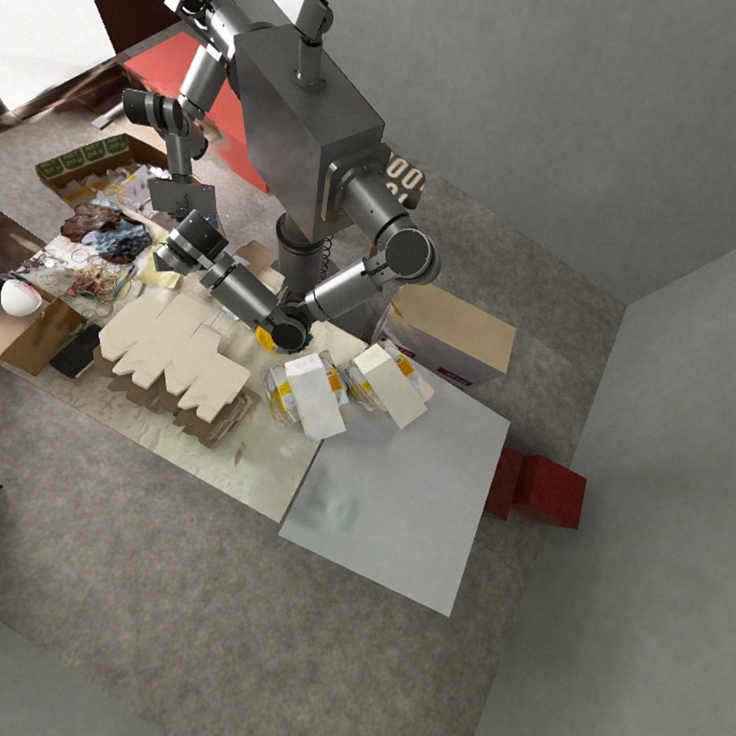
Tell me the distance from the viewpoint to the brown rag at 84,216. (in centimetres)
110.6
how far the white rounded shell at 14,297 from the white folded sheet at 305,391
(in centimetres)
75.5
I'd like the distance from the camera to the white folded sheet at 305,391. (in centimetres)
99.3
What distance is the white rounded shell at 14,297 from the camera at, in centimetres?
85.8
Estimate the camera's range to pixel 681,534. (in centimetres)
136.9
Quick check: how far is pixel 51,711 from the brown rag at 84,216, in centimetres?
170.3
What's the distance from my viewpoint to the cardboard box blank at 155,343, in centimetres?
90.4
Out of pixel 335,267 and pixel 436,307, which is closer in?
pixel 436,307
